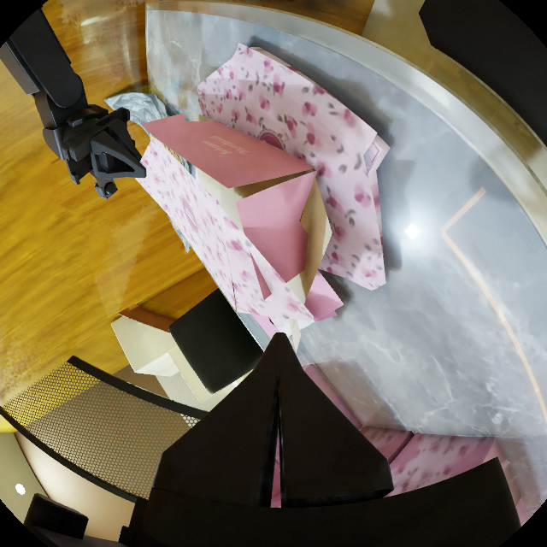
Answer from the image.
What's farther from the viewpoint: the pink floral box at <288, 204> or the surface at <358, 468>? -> the pink floral box at <288, 204>
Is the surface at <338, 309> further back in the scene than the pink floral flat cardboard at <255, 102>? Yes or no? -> yes
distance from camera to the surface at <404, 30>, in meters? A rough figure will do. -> 0.41 m
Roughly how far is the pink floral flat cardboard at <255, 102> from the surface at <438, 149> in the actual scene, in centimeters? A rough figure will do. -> 14 cm
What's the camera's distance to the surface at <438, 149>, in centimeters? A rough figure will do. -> 9 cm
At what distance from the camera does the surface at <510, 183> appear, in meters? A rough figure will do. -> 0.07 m
